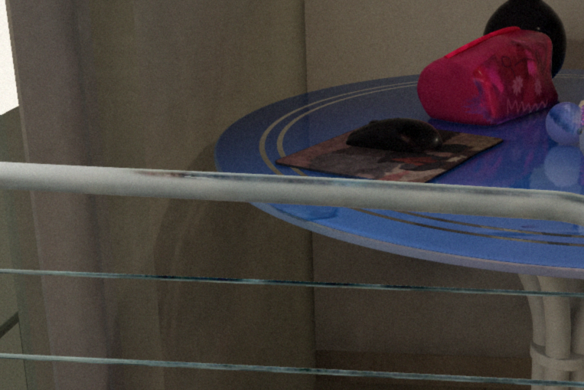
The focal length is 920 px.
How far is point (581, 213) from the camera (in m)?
0.485
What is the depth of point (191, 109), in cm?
116.8
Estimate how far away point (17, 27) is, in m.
0.834
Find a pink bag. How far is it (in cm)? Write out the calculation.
Position in the image: (500, 78)
Edge pixels: (474, 39), (503, 122)
Size in pixels = √((503 − 474)² + (122 − 39)²) = 88 px
True size ≈ 11.5 cm
Distance from the camera = focal length × true size ÷ size in pixels = 920 × 11.5 ÷ 88 = 120.2 cm
